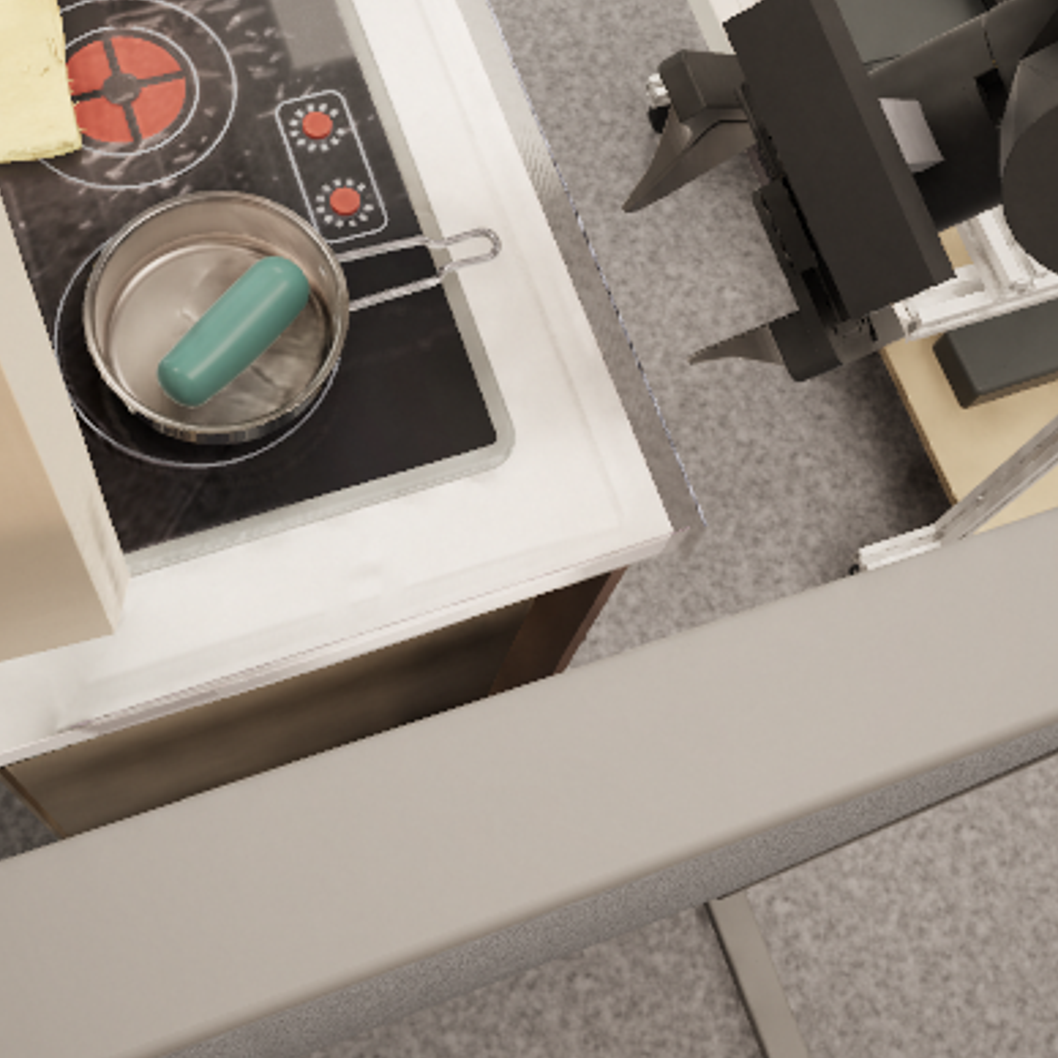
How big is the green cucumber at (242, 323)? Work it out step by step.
Physical span ≈ 6.9 cm
Opposite edges: (169, 397), (299, 267)
Span in pixels = √((299 − 169)² + (397 − 267)²) = 184 px
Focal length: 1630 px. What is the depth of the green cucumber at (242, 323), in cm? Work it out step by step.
Depth = focal length × physical span / span in pixels = 1630 × 6.9 / 184 = 61.1 cm
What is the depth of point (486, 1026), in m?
1.15
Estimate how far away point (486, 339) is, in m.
0.64
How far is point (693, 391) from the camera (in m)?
1.36
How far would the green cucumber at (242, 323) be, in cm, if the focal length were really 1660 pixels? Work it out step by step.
Depth = focal length × physical span / span in pixels = 1660 × 6.9 / 184 = 62.2 cm
